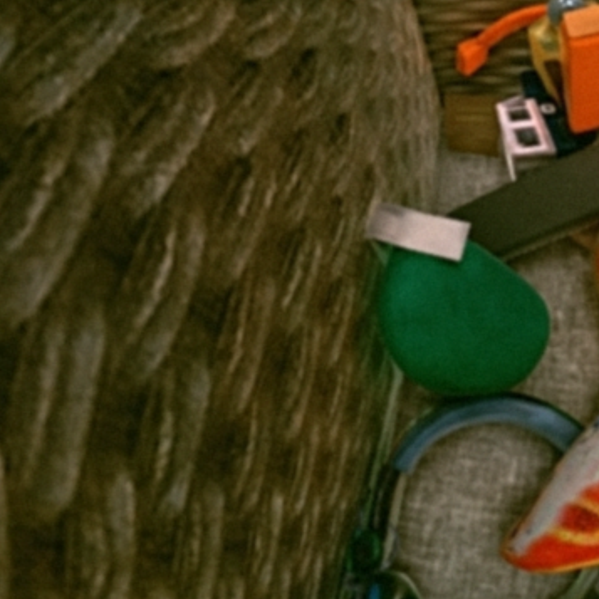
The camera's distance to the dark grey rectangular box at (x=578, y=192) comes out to 6.8 inches.
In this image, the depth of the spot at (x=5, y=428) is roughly 1.8 inches.
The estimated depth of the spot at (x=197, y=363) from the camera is 3.4 inches.
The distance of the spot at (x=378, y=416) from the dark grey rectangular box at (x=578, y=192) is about 6.8 inches.
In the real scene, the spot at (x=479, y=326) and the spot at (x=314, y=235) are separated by 3.2 inches, point to point.
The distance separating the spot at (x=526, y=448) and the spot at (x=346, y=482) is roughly 4.1 inches.
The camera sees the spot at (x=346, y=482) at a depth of 6.1 inches.
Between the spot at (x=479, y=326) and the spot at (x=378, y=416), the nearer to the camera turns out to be the spot at (x=479, y=326).
